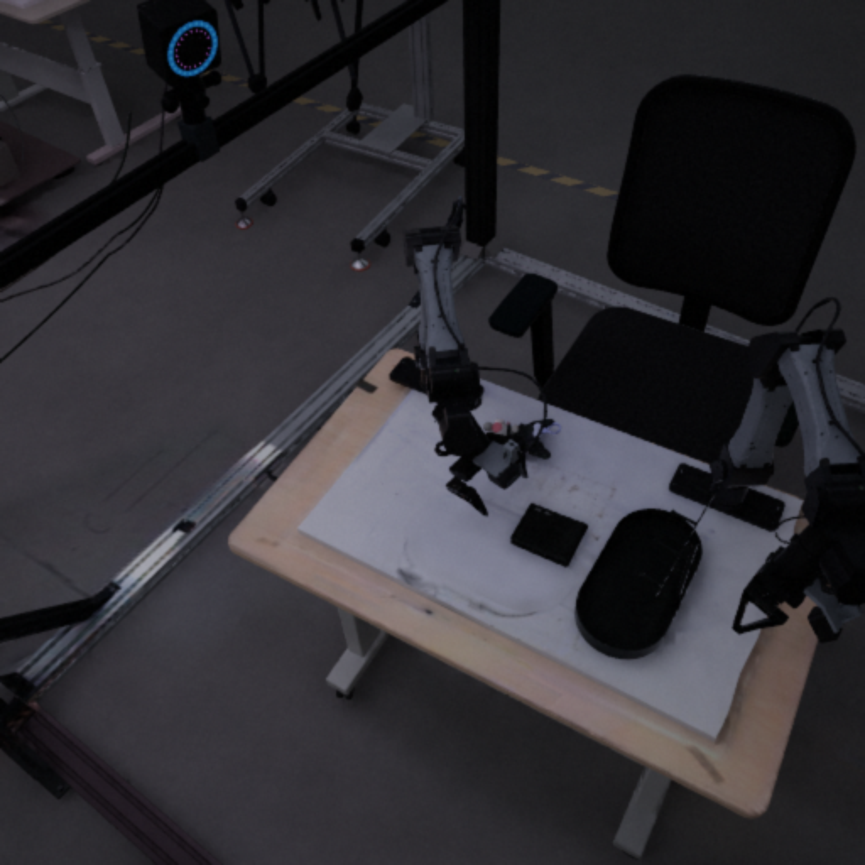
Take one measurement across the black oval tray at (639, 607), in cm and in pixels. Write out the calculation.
Physical size ≈ 15.7 cm
Opposite edges: (606, 541), (690, 583)
Size in the image = √((690 − 606)² + (583 − 541)²) = 94 px
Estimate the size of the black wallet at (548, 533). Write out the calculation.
Physical size ≈ 11.1 cm
Opposite edges: (520, 521), (577, 546)
Size in the image = √((577 − 520)² + (546 − 521)²) = 62 px
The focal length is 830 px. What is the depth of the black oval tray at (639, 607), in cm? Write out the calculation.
Depth = focal length × physical size ÷ size in the image = 830 × 15.7 ÷ 94 = 138.6 cm
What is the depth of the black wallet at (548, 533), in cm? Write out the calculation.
Depth = focal length × physical size ÷ size in the image = 830 × 11.1 ÷ 62 = 148.6 cm
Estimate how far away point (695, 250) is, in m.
2.003
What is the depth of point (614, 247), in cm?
204.9
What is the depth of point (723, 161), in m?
1.863
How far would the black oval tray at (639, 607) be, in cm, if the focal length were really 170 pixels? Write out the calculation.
Depth = focal length × physical size ÷ size in the image = 170 × 15.7 ÷ 94 = 28.4 cm
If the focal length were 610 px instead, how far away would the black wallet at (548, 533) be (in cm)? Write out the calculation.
Depth = focal length × physical size ÷ size in the image = 610 × 11.1 ÷ 62 = 109.2 cm
